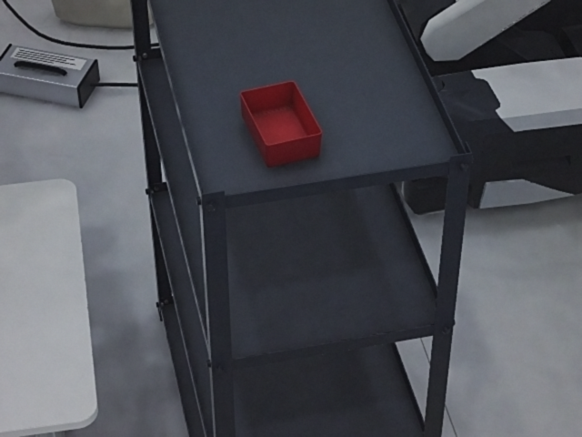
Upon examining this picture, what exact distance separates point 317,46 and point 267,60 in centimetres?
8.5

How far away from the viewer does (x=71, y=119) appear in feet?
12.549

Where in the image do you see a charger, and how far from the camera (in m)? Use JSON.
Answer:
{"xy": [15, 71], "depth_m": 3.863}

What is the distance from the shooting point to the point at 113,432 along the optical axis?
3087 mm

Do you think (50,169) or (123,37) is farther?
(123,37)

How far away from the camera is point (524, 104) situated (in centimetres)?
332.5

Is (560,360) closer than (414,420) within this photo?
No

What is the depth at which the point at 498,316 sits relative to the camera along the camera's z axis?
3.314m

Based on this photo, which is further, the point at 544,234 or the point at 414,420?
the point at 544,234

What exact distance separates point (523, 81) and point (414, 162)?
131.3 centimetres

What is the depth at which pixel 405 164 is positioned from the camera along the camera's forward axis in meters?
2.111

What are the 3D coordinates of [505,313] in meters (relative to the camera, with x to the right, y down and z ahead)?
(0.481, 0.213, 3.320)

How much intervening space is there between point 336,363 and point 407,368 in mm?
496

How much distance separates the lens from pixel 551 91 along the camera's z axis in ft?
10.986

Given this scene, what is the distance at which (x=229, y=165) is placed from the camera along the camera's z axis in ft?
6.924

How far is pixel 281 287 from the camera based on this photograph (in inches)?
94.80

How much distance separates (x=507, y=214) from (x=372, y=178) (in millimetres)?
1538

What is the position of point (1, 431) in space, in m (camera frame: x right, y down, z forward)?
(-0.460, 0.337, 2.350)

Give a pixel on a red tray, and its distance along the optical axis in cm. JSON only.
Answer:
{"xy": [294, 138], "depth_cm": 214.6}
